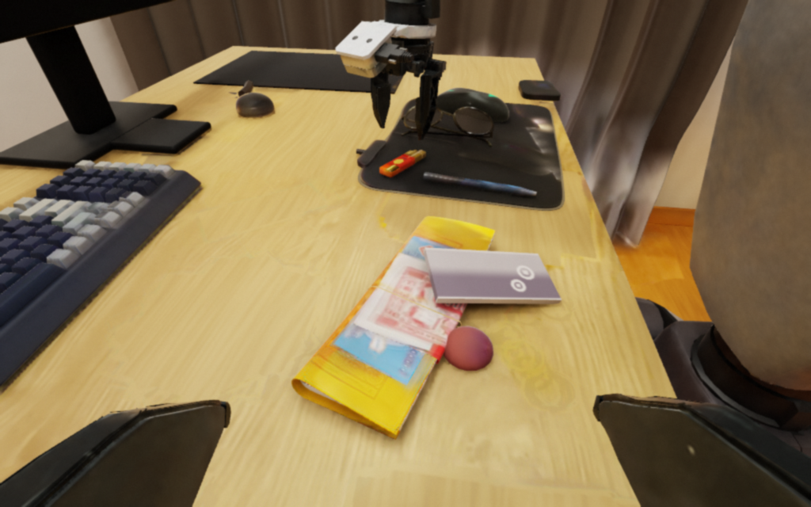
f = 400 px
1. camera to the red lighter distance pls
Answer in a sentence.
Seen from the camera, the red lighter lies at a depth of 53.9 centimeters.
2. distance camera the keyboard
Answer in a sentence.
The keyboard is at a depth of 35.7 centimeters.
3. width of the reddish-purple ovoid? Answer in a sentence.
The true width of the reddish-purple ovoid is 3.5 centimeters.
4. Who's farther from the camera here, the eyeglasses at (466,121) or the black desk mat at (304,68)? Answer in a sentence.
Comparing how far the eyeglasses at (466,121) and the black desk mat at (304,68) are from the camera, the farther is the black desk mat.
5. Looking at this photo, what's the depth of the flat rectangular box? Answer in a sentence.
In this image, the depth of the flat rectangular box is roughly 33.5 centimeters.
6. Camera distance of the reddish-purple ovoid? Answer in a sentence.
From where the picture was taken, the reddish-purple ovoid is about 29.8 centimeters away.
